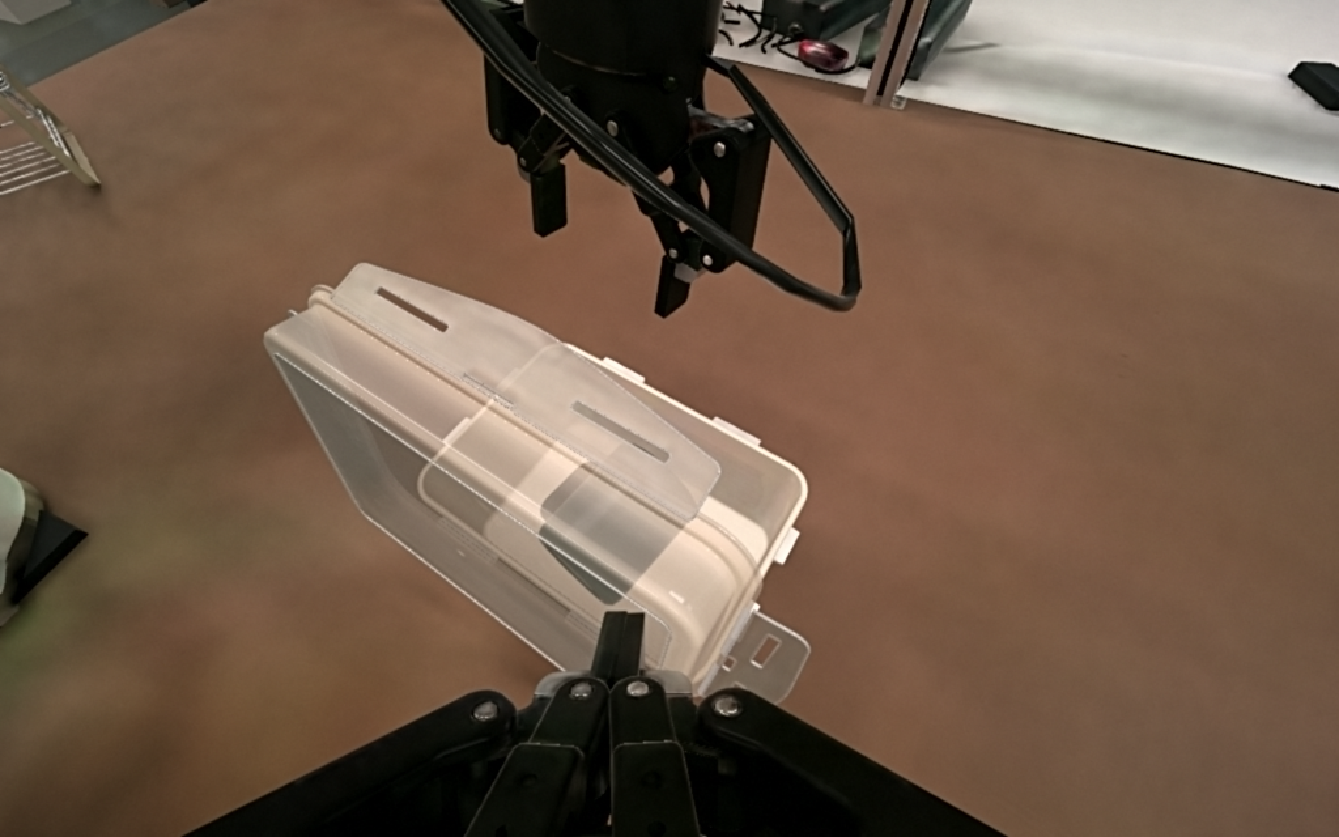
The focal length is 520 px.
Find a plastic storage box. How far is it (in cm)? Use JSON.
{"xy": [663, 538], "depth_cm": 15.7}
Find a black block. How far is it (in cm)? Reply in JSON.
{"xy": [1325, 88], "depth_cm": 73.4}
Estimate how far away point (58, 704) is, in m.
0.36
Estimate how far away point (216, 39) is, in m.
0.86
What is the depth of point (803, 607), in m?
0.39
